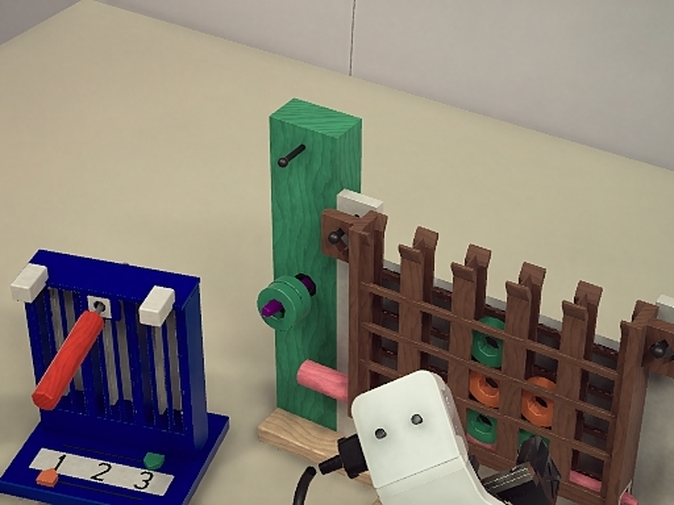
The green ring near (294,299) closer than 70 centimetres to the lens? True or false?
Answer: False
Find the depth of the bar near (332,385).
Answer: Estimated at 100.0 centimetres.
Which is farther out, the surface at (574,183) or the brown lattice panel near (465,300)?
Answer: It's the surface at (574,183).
